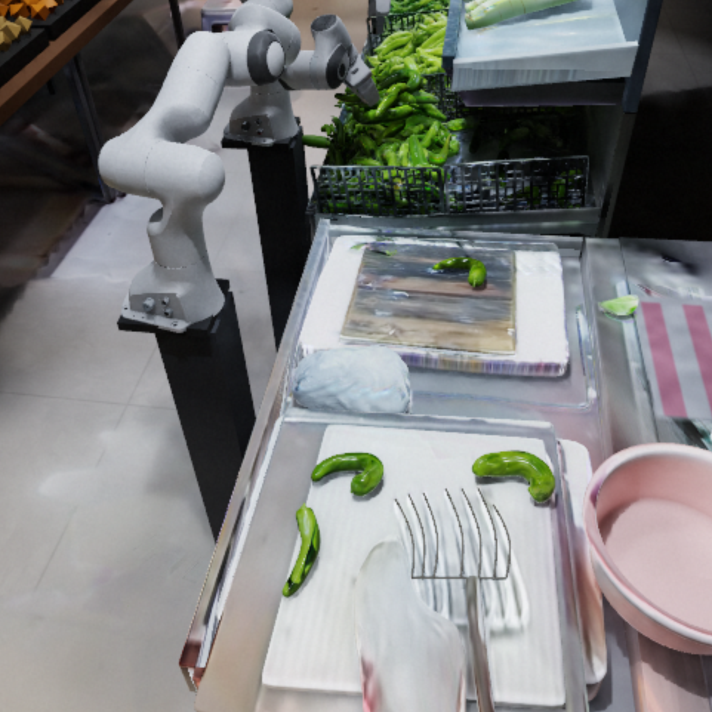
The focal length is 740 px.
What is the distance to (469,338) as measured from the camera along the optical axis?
66.41 inches

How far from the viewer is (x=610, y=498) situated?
4.253 feet

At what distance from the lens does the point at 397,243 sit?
197.9cm

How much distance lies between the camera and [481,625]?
3.706 feet

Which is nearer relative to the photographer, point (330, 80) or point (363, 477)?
point (363, 477)

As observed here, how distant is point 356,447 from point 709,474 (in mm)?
604

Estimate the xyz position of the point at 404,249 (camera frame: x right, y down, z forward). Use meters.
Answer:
(0.129, -0.283, 1.960)

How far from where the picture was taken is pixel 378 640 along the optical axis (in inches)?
43.62

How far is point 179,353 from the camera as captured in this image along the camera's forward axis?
1.623m

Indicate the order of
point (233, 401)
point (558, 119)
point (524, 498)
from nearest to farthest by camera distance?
point (524, 498)
point (233, 401)
point (558, 119)

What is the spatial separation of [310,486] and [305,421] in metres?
0.157

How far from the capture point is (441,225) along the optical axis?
2013 mm

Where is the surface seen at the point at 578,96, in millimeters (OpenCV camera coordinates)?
(520, -608, 1735)

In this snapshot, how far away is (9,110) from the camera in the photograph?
106.18 inches

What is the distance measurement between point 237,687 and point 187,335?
2.352 ft

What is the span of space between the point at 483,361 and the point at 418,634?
2.260 feet

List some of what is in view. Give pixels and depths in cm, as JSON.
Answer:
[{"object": "hook shaped green pepper", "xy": [367, 471], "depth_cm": 132.1}, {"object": "pink plastic basin", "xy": [656, 573], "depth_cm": 124.9}, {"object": "wire fork", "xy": [481, 680], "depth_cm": 107.4}, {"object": "steel tray", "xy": [261, 566], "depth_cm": 125.6}]

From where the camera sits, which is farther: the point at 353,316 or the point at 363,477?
the point at 353,316
